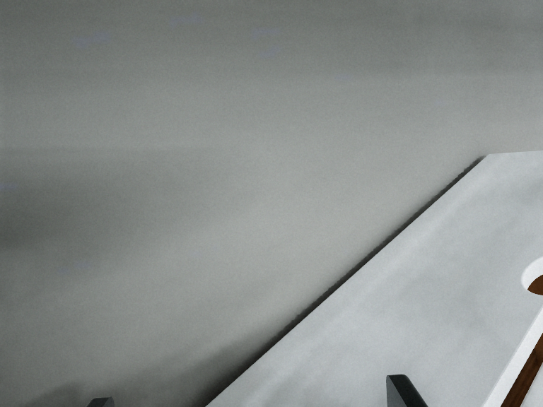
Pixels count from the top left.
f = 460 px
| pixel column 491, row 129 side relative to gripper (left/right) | right |
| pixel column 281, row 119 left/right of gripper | right |
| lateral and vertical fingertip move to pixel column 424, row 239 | right 10 cm; up 4 cm |
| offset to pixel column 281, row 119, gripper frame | right 1 cm; up 10 cm; forward 8 cm |
